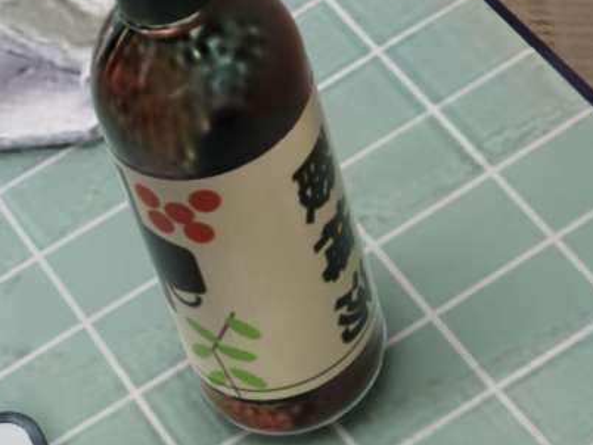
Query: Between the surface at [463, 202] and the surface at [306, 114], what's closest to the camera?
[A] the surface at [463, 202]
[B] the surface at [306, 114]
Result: B
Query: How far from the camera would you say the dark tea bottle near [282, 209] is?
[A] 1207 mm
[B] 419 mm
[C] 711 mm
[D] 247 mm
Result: C
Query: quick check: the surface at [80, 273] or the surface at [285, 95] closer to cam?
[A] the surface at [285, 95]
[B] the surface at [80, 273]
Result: A
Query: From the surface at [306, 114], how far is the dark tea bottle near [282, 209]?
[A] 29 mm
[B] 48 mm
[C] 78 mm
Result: A
